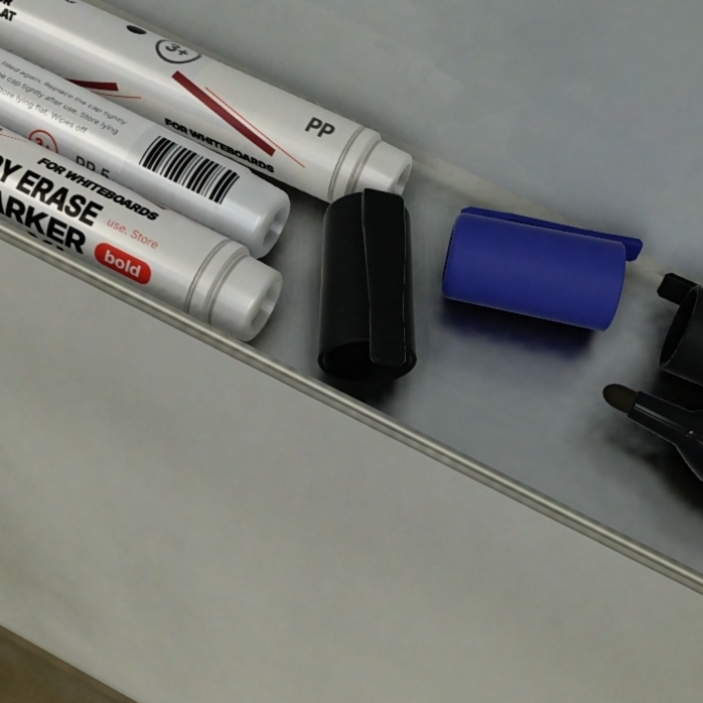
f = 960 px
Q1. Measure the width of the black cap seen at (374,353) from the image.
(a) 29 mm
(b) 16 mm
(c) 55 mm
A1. b

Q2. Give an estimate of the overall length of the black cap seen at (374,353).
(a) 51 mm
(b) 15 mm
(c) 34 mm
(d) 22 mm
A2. c

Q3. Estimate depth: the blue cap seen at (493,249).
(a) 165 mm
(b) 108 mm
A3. a

